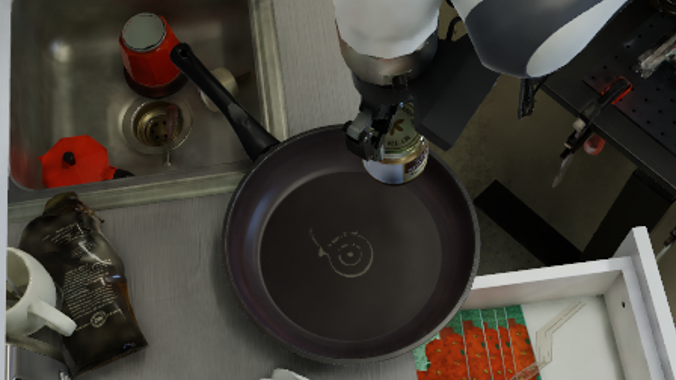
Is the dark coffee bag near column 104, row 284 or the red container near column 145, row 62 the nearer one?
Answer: dark coffee bag
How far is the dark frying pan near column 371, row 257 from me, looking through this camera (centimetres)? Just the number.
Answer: 117.2
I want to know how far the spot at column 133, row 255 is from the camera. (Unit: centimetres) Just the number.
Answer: 119.2
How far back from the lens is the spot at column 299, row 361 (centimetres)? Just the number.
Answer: 112.7
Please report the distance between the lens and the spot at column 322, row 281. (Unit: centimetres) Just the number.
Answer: 116.2
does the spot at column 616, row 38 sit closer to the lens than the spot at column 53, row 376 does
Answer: no
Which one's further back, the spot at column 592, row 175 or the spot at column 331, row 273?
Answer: spot at column 592, row 175
